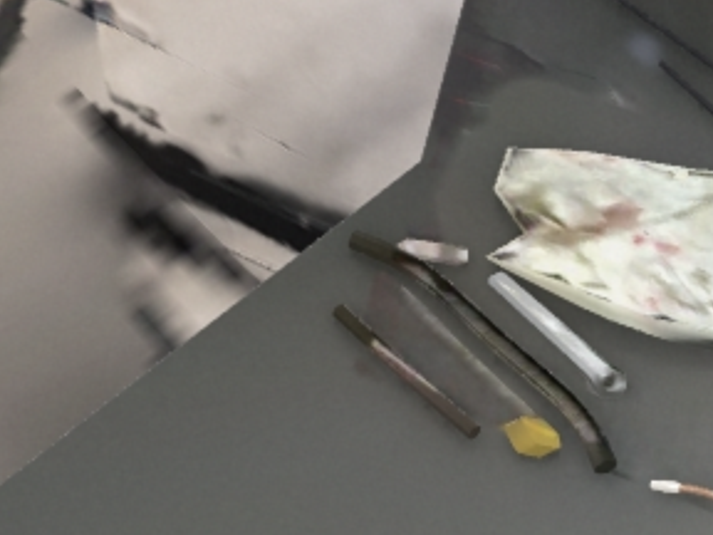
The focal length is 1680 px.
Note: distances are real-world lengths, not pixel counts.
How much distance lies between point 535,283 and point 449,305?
0.180 feet

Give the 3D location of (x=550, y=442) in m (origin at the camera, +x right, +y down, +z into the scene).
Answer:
(0.110, 0.099, 0.947)

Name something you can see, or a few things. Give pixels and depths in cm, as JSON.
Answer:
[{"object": "rod", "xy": [342, 318], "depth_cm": 103.2}, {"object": "stained cream rag", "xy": [630, 211], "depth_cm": 100.0}, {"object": "dark curved bar", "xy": [389, 258], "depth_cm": 104.6}]

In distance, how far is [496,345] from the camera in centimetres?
99.1

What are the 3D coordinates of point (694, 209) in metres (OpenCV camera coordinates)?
(0.202, -0.035, 0.992)

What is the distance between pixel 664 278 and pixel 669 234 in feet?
0.105

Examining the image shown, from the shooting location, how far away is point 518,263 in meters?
1.010

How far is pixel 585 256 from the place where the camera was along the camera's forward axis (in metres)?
0.991

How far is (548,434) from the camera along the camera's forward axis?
0.952m

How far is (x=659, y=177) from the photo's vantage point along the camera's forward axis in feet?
3.321

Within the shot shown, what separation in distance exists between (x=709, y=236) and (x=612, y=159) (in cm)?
8.5

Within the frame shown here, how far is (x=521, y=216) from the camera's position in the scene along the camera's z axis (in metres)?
1.030

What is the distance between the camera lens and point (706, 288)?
3.144 ft

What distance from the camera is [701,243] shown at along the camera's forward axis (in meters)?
0.977
